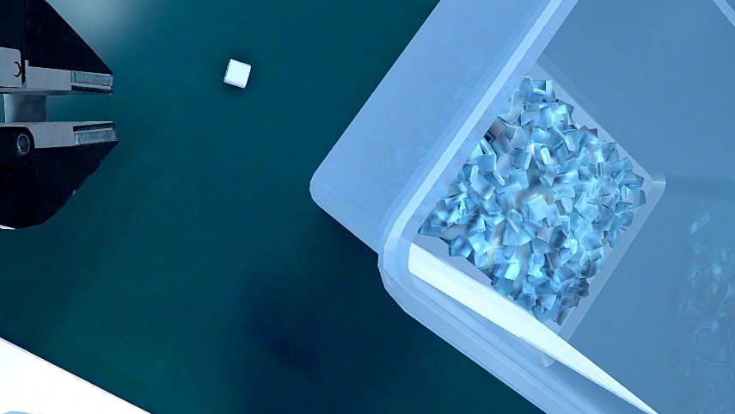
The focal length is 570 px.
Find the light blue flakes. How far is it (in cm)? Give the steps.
Location: (537, 169)
Opposite edges: (514, 207), (556, 160)
Apparent size = sqrt((556 - 514)**2 + (207 - 160)**2) = 63 px
Actual size ~ 3.4 cm
Depth = focal length * actual size / apparent size = 570 * 3.4 / 63 = 30.8 cm
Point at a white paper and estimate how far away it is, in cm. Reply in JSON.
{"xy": [423, 261], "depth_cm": 22.2}
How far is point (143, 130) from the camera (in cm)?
24.8
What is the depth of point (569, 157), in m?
0.29
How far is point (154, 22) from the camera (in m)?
0.25
